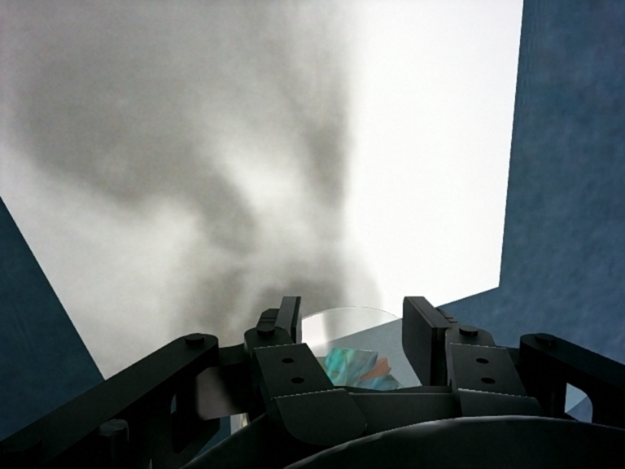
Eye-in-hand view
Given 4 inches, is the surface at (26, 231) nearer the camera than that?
Nope.
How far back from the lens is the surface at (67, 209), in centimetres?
17.5 centimetres.
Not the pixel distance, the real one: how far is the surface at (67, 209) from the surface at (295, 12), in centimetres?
12.0 centimetres.
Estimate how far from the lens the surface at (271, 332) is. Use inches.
4.6 inches.
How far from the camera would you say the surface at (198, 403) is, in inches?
4.3 inches.
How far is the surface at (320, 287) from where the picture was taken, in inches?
9.0 inches.
